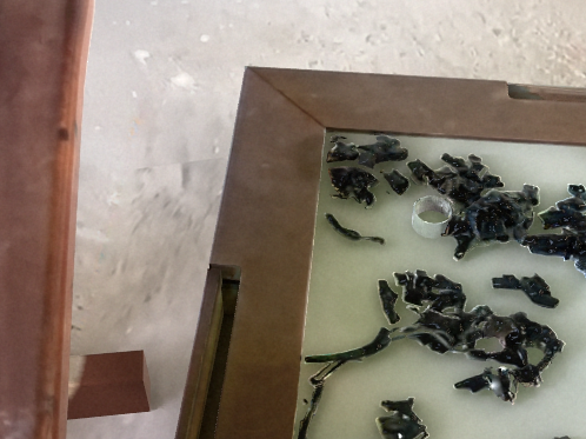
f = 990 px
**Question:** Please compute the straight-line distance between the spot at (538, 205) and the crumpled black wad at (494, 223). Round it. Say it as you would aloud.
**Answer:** six centimetres

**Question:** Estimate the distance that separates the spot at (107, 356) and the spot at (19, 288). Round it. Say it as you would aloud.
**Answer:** eighty-nine centimetres

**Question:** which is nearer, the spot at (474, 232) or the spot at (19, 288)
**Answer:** the spot at (19, 288)

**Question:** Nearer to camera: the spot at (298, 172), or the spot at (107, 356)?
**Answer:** the spot at (298, 172)

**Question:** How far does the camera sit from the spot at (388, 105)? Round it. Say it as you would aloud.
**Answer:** one hundred two centimetres

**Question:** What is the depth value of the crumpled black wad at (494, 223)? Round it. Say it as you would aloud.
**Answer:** eighty-nine centimetres

